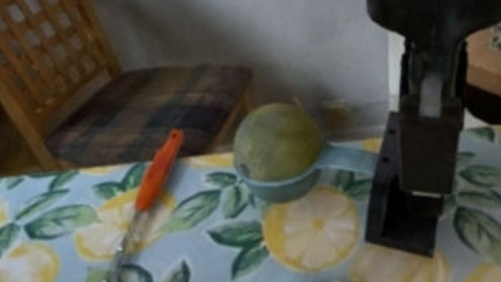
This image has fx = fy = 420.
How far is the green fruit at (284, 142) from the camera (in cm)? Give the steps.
Physical span ~ 6.4 cm
Opposite edges: (233, 142), (323, 142)
Span in the image = 323 - 233 = 90 px
Distance from the camera = focal length * physical span / span in the image = 420 * 6.4 / 90 = 29.9 cm
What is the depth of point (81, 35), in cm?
118.0
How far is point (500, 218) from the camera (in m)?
0.310
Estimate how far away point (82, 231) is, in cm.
34.4
